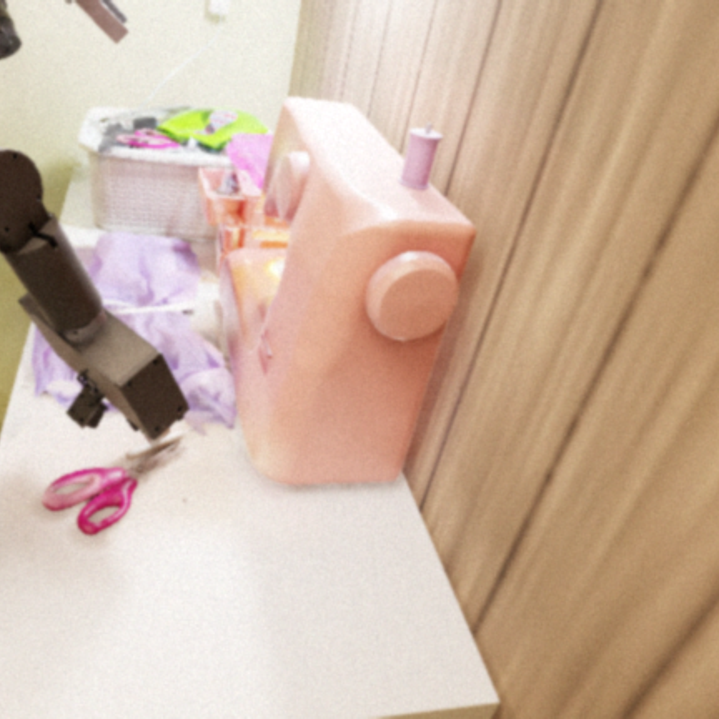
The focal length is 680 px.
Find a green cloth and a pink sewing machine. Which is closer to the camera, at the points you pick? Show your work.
Green cloth: pixel (190, 125), depth ≈ 117.0 cm
Pink sewing machine: pixel (303, 342), depth ≈ 61.9 cm
Compare the depths: 61.9 < 117.0
Closer to the camera: pink sewing machine
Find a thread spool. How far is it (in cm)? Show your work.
Location: (421, 147)
Opposite edges: (411, 188), (426, 135)
Span in the image = √((426 - 411)² + (188 - 135)²) = 55 px
Actual span ≈ 4.8 cm
Depth = focal length · actual span / span in the image = 680 · 4.8 / 55 = 59.3 cm
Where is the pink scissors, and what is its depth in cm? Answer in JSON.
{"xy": [114, 495], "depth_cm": 64.8}
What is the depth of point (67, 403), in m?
0.75
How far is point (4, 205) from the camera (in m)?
0.46
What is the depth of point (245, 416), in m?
0.74
